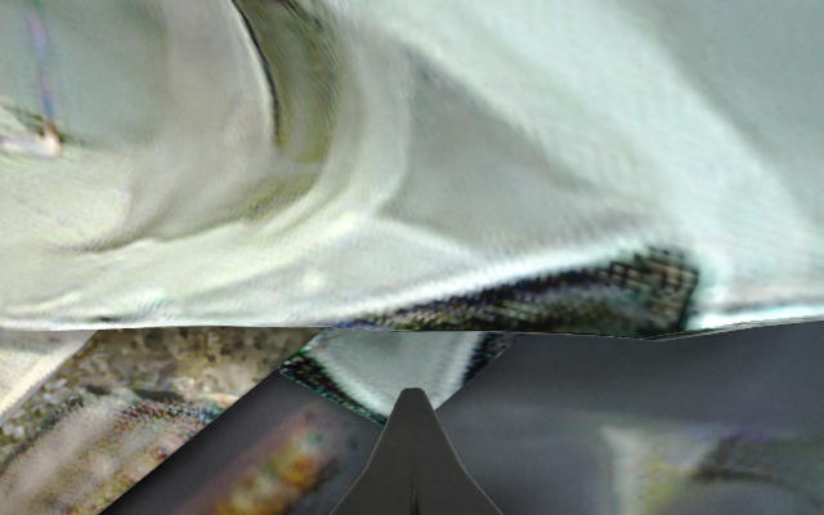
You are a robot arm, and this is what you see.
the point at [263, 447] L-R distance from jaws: 4.2 centimetres left.
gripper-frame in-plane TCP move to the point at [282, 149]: 2.6 centimetres left; 5.5 centimetres up.
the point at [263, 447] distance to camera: 13.7 centimetres.
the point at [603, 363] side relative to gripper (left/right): Right.
